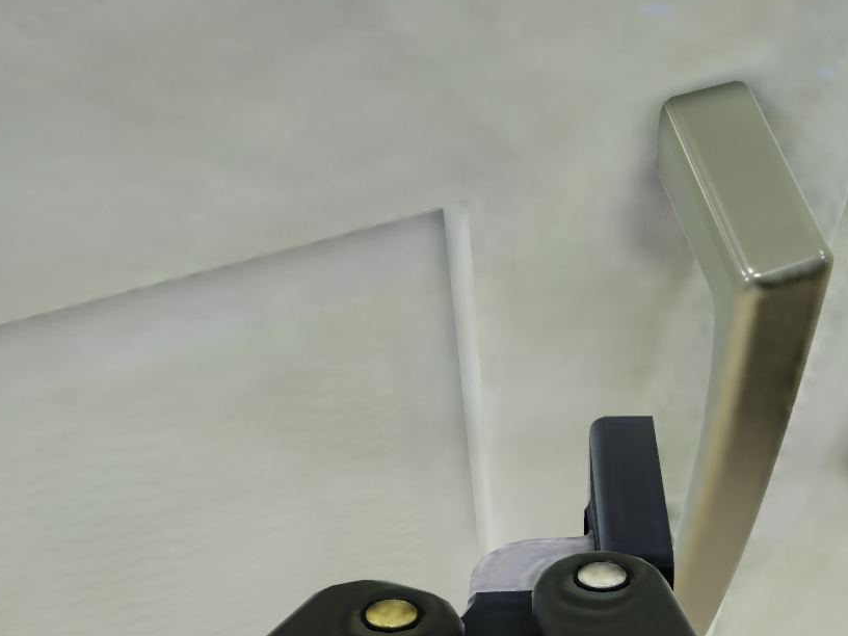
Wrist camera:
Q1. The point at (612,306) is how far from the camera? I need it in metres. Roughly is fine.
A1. 0.22

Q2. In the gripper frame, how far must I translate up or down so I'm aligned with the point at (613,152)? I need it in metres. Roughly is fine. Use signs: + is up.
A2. +0.04

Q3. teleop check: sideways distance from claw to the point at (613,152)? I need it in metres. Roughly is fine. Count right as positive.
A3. -0.02

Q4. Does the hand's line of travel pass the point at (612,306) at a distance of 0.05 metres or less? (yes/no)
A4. Yes

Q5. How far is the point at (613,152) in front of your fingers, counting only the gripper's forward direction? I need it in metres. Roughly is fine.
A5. 0.02

